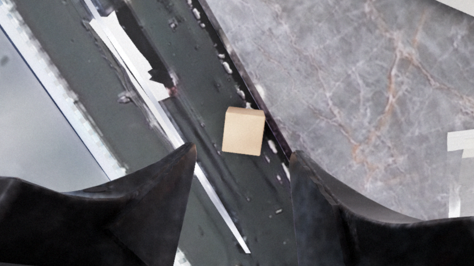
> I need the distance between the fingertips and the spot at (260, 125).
37 millimeters
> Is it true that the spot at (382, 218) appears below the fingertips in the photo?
yes
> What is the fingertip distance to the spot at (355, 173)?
110 millimeters
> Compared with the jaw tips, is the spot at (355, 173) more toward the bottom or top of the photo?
bottom
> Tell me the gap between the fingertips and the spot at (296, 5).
103 millimeters
